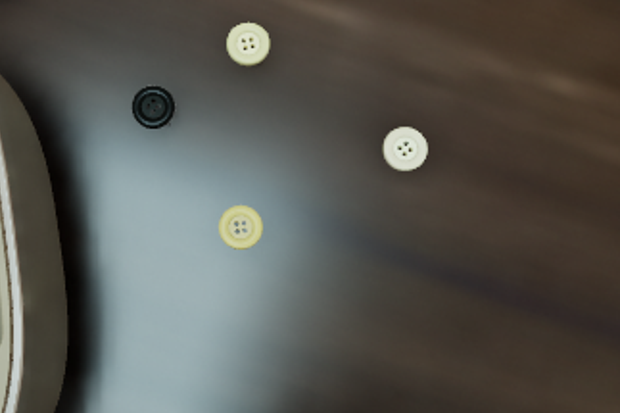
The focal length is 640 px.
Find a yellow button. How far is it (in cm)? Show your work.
Position in the image: (258, 225)
Endpoints: (218, 227), (262, 227)
Apparent span = 262 - 218 = 44 px
True span ≈ 1.1 cm
Depth = focal length * true span / apparent span = 640 * 1.1 / 44 = 16.0 cm
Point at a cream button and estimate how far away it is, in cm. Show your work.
Position in the image: (258, 33)
Endpoints: (226, 44), (270, 44)
Apparent span = 270 - 226 = 44 px
True span ≈ 1.1 cm
Depth = focal length * true span / apparent span = 640 * 1.1 / 44 = 16.0 cm
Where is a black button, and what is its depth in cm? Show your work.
Position in the image: (156, 95)
Endpoints: (132, 107), (174, 107)
Apparent span = 174 - 132 = 42 px
True span ≈ 1.1 cm
Depth = focal length * true span / apparent span = 640 * 1.1 / 42 = 16.8 cm
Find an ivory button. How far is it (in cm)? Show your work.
Position in the image: (411, 135)
Endpoints: (388, 165), (420, 133)
Apparent span = sqrt((420 - 388)^2 + (165 - 133)^2) = 45 px
True span ≈ 1.1 cm
Depth = focal length * true span / apparent span = 640 * 1.1 / 45 = 15.6 cm
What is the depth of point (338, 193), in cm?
16.4
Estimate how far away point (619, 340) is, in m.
0.16
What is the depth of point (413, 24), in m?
0.17
